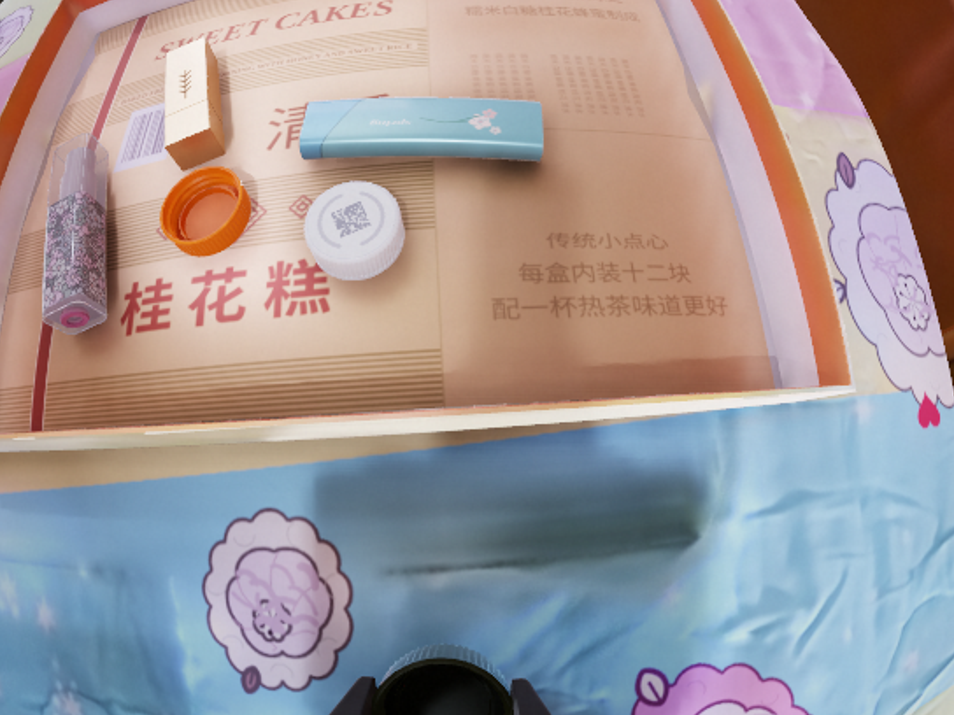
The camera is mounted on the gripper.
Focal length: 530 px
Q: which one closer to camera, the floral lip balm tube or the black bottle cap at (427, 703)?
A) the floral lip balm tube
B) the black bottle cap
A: B
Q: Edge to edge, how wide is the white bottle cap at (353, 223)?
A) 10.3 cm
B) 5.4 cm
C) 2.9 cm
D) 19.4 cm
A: C
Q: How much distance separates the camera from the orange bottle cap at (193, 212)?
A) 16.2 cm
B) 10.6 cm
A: A
